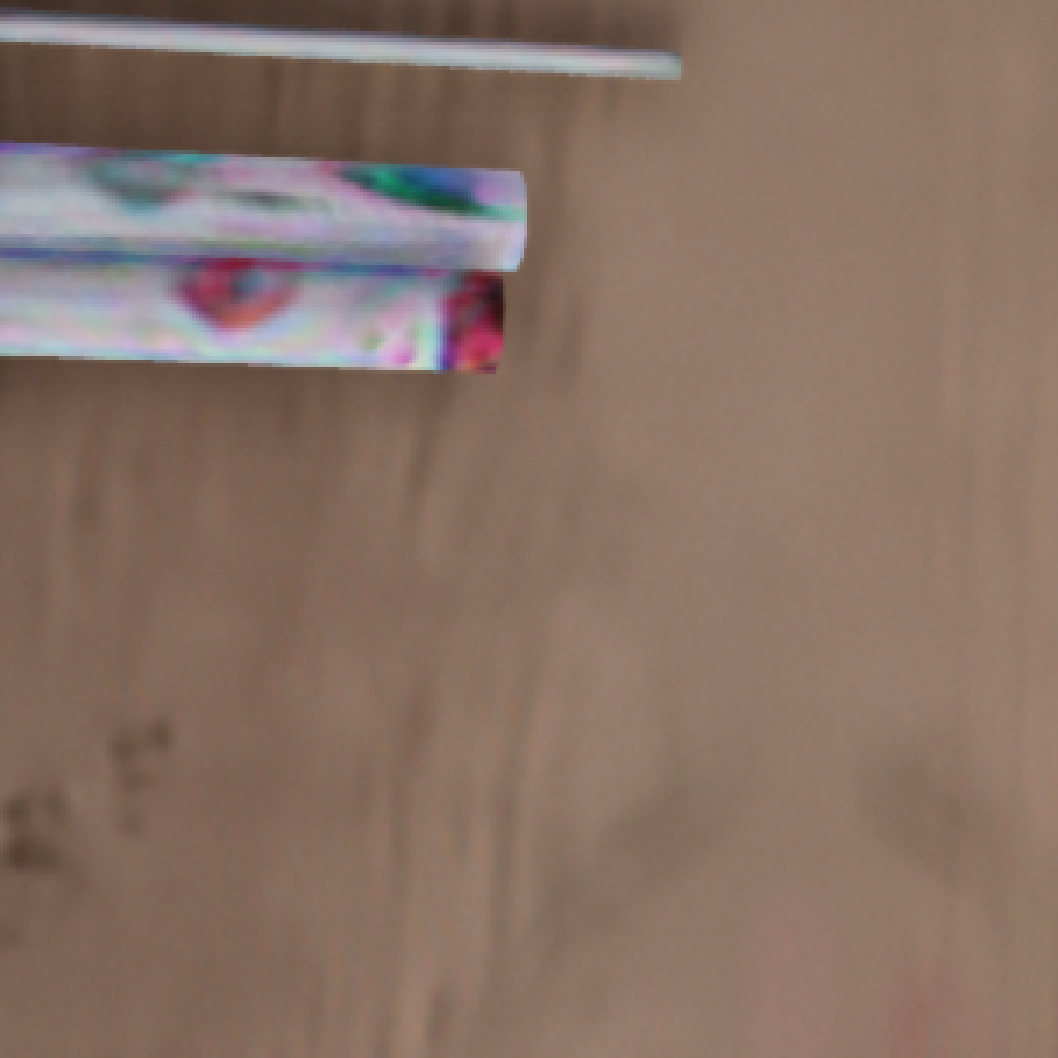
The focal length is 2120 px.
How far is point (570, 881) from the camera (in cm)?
25.7
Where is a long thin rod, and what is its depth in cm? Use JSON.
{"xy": [420, 50], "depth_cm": 24.3}
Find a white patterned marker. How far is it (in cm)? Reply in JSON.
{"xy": [378, 298], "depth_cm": 21.1}
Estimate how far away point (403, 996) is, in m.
0.25
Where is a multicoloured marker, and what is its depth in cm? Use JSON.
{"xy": [225, 197], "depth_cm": 20.9}
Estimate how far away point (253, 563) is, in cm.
24.5
